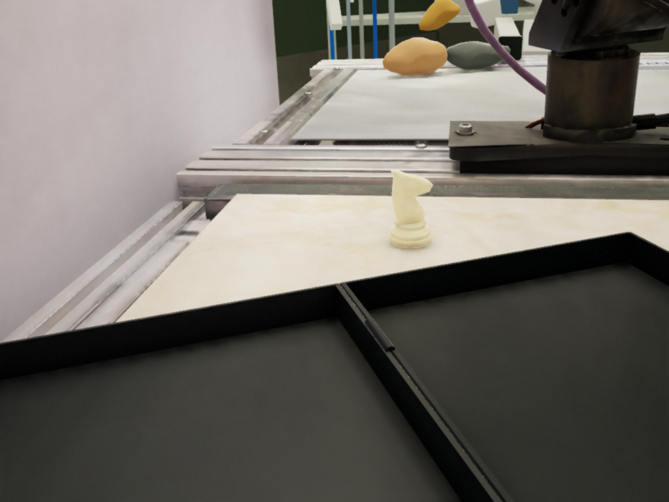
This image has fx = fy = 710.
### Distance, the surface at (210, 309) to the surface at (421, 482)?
About 12.4 centimeters.

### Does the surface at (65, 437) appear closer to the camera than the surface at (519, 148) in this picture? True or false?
True.

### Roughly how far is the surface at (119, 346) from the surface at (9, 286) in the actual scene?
About 10.4 centimeters.

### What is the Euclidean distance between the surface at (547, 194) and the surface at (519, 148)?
About 4.8 centimeters.

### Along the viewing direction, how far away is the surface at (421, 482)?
About 22.1 centimeters.

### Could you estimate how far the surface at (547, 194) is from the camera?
About 48.1 centimeters.

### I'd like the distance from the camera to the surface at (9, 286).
About 36.4 centimeters.

